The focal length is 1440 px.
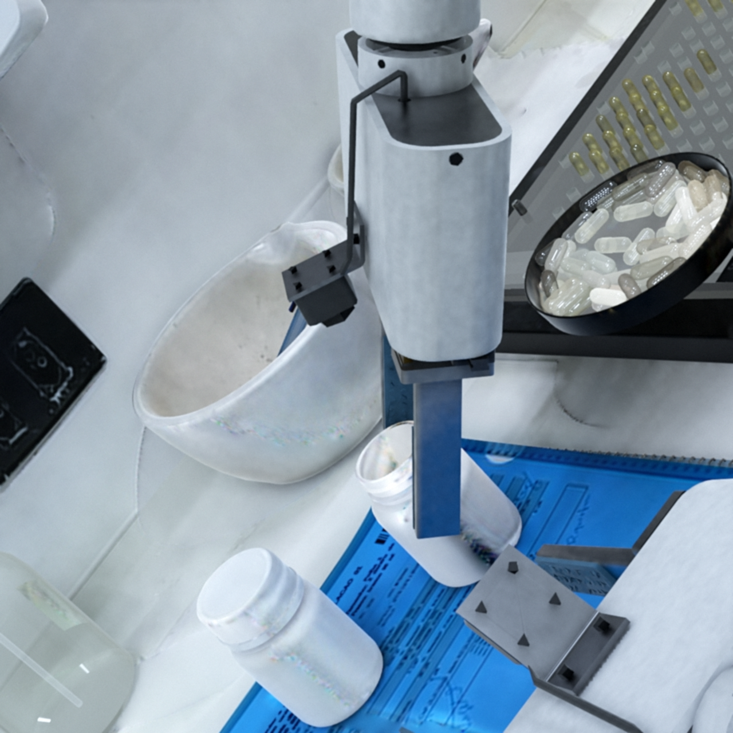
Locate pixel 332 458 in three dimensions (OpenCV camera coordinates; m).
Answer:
(-0.020, 0.055, 0.861)

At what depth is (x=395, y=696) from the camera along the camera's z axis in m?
0.663

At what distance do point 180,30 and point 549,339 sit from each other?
0.368 meters

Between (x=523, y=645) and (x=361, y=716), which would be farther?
(x=361, y=716)

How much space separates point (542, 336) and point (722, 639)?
430 millimetres

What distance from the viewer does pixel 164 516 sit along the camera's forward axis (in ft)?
3.131

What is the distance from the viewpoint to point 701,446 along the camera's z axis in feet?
2.218

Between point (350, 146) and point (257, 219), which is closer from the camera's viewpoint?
point (350, 146)

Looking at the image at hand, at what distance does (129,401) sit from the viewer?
973 millimetres

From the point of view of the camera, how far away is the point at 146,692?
0.818m

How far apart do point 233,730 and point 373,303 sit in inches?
10.30

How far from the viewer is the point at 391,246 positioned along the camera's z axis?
0.539 meters

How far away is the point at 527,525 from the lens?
690 mm

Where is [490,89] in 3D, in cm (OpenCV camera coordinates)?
(9.6, -21.5, 111.8)

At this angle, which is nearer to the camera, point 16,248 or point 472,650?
point 472,650

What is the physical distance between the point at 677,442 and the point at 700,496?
0.790ft

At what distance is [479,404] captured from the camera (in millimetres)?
817

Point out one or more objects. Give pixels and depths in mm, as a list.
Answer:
- capsule shell (630, 185): 737 mm
